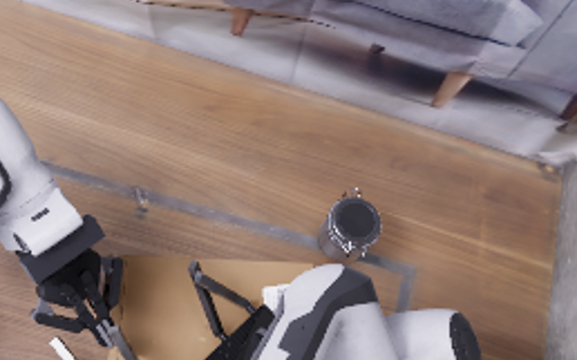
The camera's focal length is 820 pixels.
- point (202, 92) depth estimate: 1.32 metres
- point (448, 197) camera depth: 1.34 metres
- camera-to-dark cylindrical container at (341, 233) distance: 1.18 metres
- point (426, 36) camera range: 1.18 metres
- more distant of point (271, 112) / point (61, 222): Point (271, 112)
